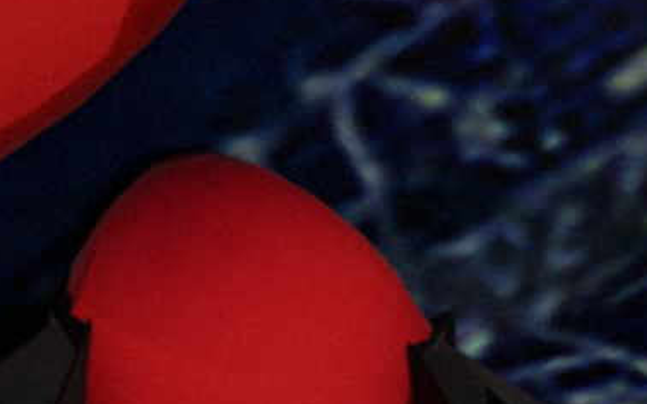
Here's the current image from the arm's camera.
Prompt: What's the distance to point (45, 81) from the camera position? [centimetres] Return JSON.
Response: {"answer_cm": 12.4}

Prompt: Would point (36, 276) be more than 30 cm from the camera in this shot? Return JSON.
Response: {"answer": false}

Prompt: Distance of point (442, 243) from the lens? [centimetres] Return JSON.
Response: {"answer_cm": 19.7}

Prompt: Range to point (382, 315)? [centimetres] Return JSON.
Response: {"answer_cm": 13.2}

